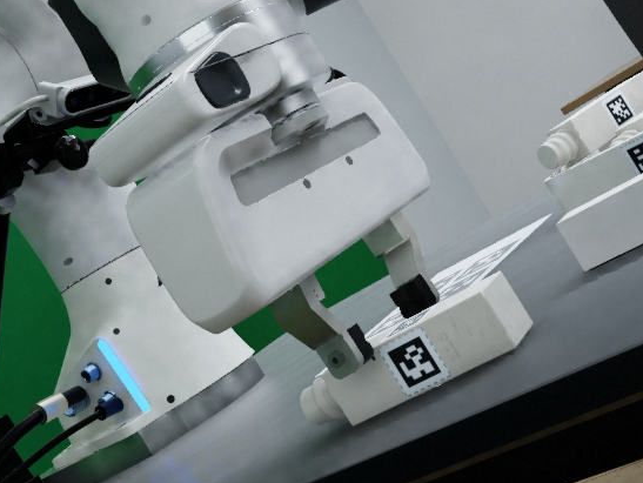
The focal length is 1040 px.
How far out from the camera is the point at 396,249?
552mm

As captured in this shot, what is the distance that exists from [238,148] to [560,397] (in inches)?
6.66

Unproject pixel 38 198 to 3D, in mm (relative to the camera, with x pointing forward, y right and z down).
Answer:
(932, -251, -39)

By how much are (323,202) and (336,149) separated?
0.05 m

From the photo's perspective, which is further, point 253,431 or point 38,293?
point 38,293

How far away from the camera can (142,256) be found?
947 millimetres

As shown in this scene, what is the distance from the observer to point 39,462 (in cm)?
145.3

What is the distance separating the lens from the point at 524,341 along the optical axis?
469mm

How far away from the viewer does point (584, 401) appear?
0.38 meters

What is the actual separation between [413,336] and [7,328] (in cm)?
113.5

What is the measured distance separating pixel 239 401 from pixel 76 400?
15.2cm

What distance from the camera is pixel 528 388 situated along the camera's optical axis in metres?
0.39

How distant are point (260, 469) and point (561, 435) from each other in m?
0.18

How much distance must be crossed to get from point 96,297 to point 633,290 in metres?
0.60

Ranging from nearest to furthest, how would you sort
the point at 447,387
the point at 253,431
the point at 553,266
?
1. the point at 447,387
2. the point at 553,266
3. the point at 253,431

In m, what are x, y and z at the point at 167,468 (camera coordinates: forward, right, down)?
(0.783, -0.114, 0.168)

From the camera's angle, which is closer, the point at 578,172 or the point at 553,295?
the point at 553,295

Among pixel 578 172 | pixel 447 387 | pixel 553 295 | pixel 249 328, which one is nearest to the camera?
pixel 447 387

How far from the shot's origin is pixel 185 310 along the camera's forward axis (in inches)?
17.16

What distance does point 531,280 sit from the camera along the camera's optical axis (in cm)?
61.0

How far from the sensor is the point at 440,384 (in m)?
0.49

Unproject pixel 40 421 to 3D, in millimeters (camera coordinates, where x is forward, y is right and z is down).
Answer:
(917, -243, 155)

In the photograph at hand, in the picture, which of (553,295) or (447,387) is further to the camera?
(553,295)
